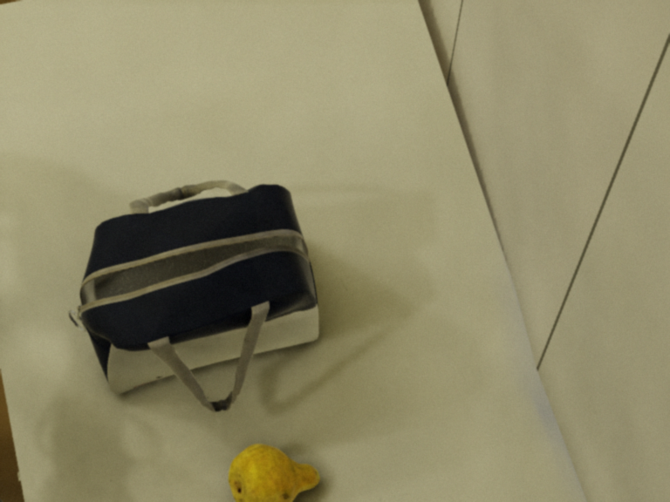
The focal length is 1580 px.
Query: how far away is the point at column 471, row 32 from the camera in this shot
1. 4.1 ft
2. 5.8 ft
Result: 2
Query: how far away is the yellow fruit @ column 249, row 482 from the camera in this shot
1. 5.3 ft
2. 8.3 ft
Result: 1
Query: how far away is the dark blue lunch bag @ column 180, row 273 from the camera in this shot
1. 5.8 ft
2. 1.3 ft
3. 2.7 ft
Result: 1
